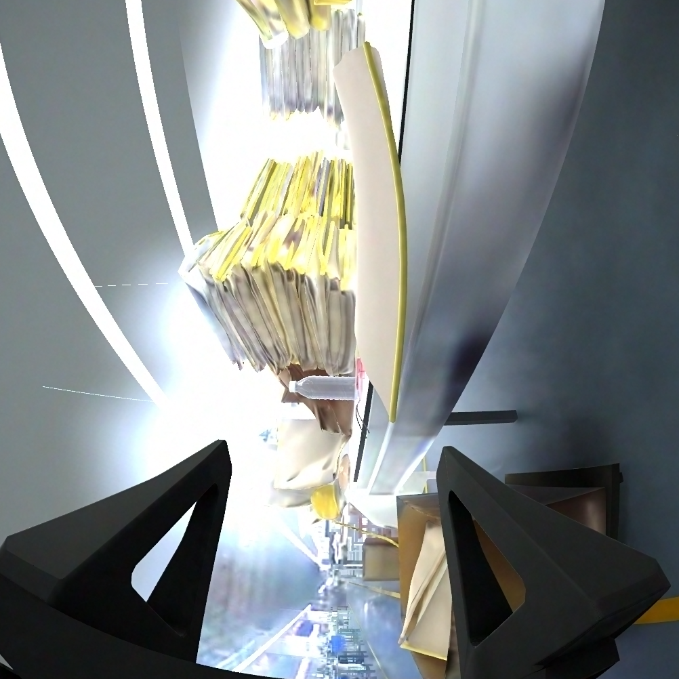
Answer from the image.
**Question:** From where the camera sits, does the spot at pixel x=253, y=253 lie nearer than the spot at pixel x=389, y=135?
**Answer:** No

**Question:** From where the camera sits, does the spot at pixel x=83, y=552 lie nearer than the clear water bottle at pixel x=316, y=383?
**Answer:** Yes

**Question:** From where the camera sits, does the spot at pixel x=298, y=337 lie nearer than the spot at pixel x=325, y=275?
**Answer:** No

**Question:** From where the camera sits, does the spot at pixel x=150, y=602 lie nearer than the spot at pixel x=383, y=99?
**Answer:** Yes

